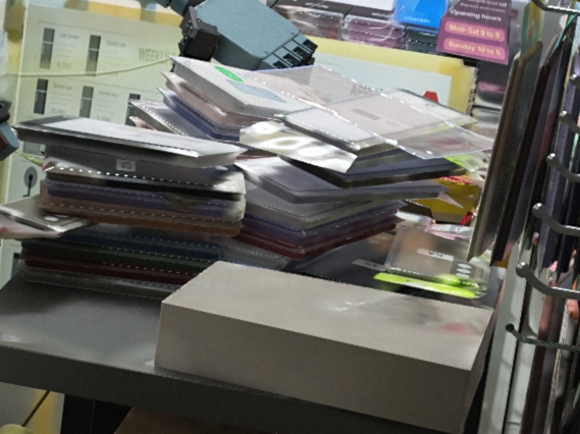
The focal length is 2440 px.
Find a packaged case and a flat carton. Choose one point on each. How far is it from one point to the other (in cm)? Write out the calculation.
Packaged case: pixel (176, 150), depth ≈ 198.6 cm
Flat carton: pixel (314, 349), depth ≈ 183.4 cm
Offset in the image plane ≈ 18.6 cm
Depth offset = 198.6 - 183.4 = 15.2 cm
Distance = √(offset in the image plane² + depth offset²) = √(18.6² + 15.2²) = 24.0 cm
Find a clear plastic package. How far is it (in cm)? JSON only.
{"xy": [349, 92], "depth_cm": 212.8}
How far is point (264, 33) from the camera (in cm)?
246.2
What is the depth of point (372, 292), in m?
1.952
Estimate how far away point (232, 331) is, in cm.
184.8
